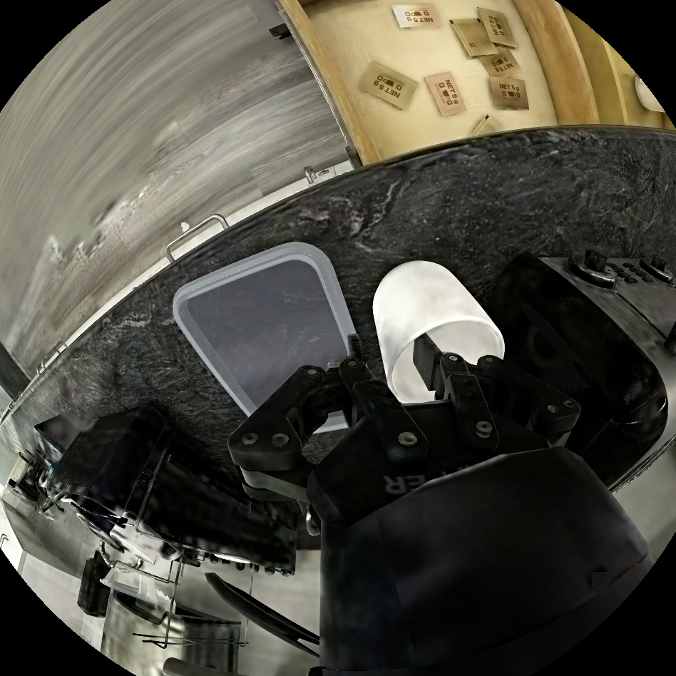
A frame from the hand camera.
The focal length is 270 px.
The Euclidean distance from the brown packet at [473, 53] to the black ridged box at [108, 473] measures 665 mm.
Given the single packet at [384, 83] and the spot at pixel [77, 257], the farther one from the lens is the spot at pixel [77, 257].
The camera depth at the brown packet at [473, 53] is 175 mm.
Along the optical axis, the spot at pixel [192, 170] is offset behind the spot at pixel [581, 314] by 707 mm.
Between the single packet at [384, 83] and the spot at pixel [102, 292], the distance is 1668 mm.
When the spot at pixel [137, 180] and the black ridged box at [108, 473] are compared by camera distance, the farther is the spot at pixel [137, 180].
From the viewpoint of this photo, the spot at pixel [351, 63] is 204 mm away.
